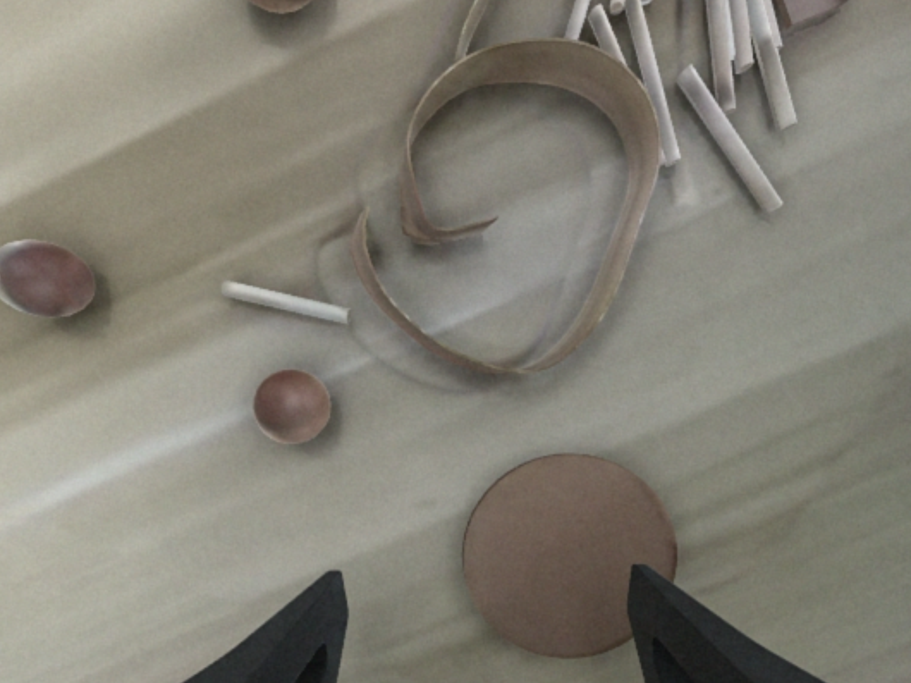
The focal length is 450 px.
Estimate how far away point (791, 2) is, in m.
0.131
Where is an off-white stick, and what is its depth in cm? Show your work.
Pixel: (693, 92)
Edges: (682, 70), (774, 209)
Size in pixels = √((774 − 682)² + (209 − 70)²) = 167 px
Actual size ≈ 4.9 cm
Depth = focal length × actual size / size in pixels = 450 × 4.9 / 167 = 13.2 cm
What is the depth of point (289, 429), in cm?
13.4
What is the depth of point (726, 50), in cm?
13.0
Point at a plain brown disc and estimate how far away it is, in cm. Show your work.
Pixel: (549, 589)
Edges: (505, 639), (627, 469)
Size in pixels = √((627 − 505)² + (639 − 469)²) = 209 px
Actual size ≈ 7.5 cm
Depth = focal length × actual size / size in pixels = 450 × 7.5 / 209 = 16.1 cm
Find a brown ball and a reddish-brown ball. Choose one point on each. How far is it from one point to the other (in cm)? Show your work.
Brown ball: at (286, 393), depth ≈ 13.4 cm
Reddish-brown ball: at (47, 288), depth ≈ 13.0 cm
Gap across the image ≈ 7.4 cm
Depth gap = 13.4 − 13.0 = 0.4 cm
Straight-line distance = √(gap across the image² + depth gap²) = √(7.4² + 0.4²) = 7.4 cm
